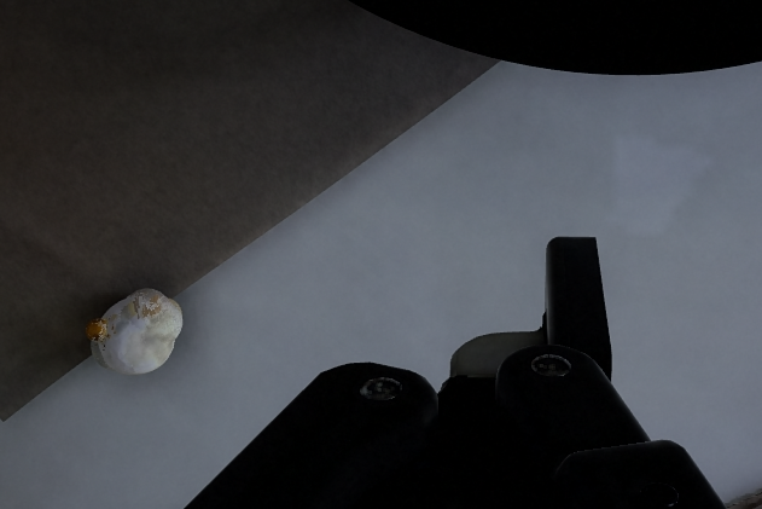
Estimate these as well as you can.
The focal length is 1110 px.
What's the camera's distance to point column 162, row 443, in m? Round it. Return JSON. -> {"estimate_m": 0.27}
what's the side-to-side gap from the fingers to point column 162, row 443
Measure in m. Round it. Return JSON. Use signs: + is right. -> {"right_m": -0.12}
